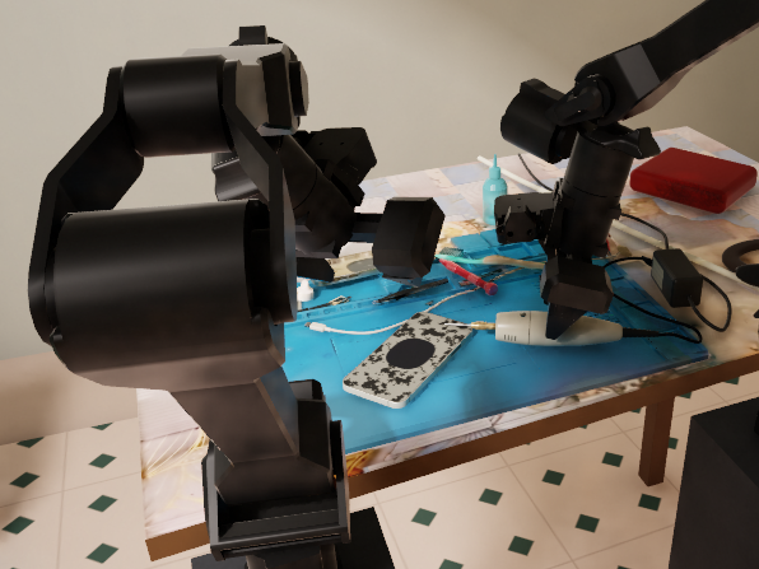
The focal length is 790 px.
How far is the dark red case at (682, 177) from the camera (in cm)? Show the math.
Real size ≈ 15.8 cm
Endpoints: (638, 166), (745, 193)
Apparent size = √((745 − 638)² + (193 − 166)²) = 110 px
Depth = focal length × real size ÷ apparent size = 790 × 15.8 ÷ 110 = 113.5 cm
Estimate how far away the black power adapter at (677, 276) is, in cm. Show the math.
Real size ≈ 4.7 cm
Endpoints: (659, 289), (693, 266)
Apparent size = √((693 − 659)² + (289 − 266)²) = 41 px
Depth = focal length × real size ÷ apparent size = 790 × 4.7 ÷ 41 = 90.6 cm
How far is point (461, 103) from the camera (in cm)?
227.5
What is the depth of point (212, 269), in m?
0.257
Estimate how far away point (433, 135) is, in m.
2.287
